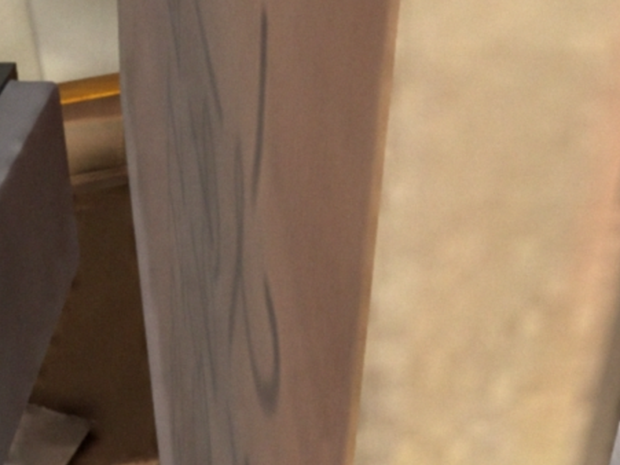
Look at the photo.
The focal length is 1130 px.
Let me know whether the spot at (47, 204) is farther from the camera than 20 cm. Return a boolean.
false
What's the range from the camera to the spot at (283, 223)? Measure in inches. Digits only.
3.1
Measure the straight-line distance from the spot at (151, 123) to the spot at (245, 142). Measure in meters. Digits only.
0.138
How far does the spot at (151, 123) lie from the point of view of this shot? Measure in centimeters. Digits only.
23.1
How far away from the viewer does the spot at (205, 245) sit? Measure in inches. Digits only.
5.3
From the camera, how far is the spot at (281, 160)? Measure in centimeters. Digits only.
7.9
